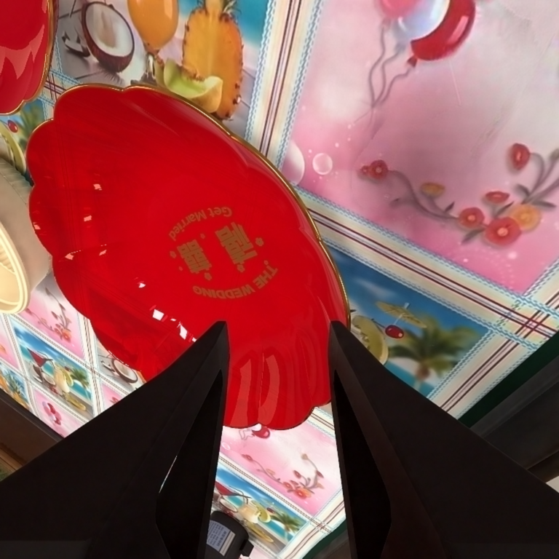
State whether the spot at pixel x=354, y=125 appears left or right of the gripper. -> right
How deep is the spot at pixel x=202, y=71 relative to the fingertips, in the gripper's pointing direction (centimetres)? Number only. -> 11.6
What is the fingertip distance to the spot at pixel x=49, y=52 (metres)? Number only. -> 0.184
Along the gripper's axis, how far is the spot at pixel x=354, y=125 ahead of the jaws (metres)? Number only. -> 0.082
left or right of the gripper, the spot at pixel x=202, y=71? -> left
